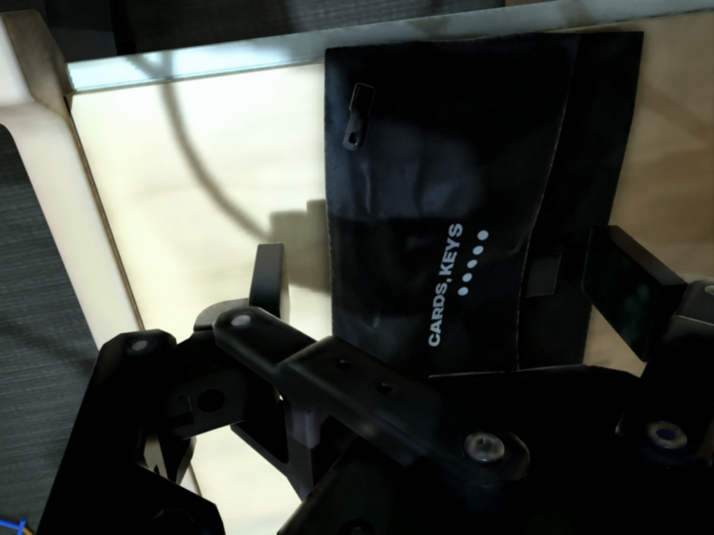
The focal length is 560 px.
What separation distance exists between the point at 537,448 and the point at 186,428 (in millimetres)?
68

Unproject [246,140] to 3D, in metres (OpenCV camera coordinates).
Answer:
(-0.037, -0.043, 0.191)

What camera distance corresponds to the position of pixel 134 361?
102 millimetres

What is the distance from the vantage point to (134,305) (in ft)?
0.708

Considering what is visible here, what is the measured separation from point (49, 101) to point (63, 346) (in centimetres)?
98.0

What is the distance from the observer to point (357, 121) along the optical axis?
0.531 feet

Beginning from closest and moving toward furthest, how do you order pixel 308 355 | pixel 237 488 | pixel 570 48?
pixel 308 355 → pixel 570 48 → pixel 237 488

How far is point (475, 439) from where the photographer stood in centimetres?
7.5

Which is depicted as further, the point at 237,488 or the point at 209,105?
the point at 237,488

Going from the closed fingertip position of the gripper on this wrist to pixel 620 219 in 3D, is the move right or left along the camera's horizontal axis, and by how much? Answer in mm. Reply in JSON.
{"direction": "right", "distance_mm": 78}

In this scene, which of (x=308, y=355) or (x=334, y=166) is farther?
(x=334, y=166)

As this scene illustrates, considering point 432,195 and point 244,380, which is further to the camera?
point 432,195

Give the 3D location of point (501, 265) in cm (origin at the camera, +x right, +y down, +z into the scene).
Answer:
(5.1, -0.1, 20.0)

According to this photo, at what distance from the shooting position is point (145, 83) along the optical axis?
184 millimetres

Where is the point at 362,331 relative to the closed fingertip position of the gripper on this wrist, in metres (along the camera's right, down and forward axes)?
(-0.021, 0.029, 0.031)

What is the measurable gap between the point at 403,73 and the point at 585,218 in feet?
0.307

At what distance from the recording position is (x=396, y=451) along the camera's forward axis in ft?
0.261

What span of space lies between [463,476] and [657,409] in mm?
32

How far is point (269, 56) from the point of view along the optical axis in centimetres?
18.1

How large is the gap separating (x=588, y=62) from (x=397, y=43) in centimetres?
6.8

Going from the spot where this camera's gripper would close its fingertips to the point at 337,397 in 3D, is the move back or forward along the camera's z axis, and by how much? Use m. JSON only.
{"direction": "back", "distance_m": 0.087}

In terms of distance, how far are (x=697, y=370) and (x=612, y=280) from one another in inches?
2.47

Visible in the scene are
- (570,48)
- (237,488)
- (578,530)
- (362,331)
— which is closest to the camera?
(578,530)

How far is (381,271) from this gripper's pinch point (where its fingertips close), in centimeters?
2.4

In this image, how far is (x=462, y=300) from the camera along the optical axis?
0.208 meters

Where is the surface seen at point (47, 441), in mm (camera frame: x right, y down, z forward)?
(-616, 346, 1121)

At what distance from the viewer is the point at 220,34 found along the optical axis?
80.8 centimetres
